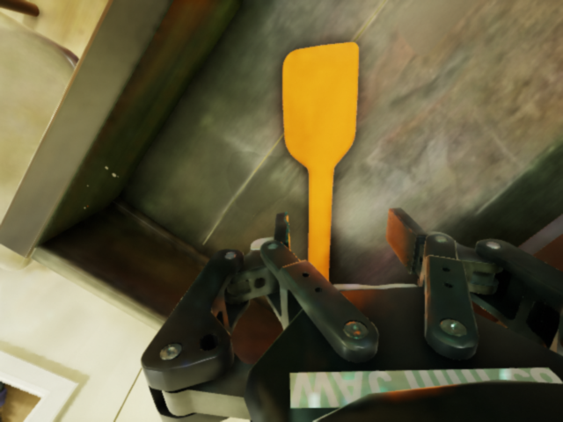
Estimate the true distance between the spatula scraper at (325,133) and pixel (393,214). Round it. 9 centimetres
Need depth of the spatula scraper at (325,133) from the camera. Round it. 21 centimetres
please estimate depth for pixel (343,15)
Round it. 19 centimetres
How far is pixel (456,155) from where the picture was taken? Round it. 23 centimetres
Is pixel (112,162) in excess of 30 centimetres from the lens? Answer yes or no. no
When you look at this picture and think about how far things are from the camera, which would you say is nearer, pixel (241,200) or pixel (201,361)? pixel (201,361)
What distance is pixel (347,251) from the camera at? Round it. 26 centimetres
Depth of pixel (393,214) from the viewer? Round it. 15 centimetres
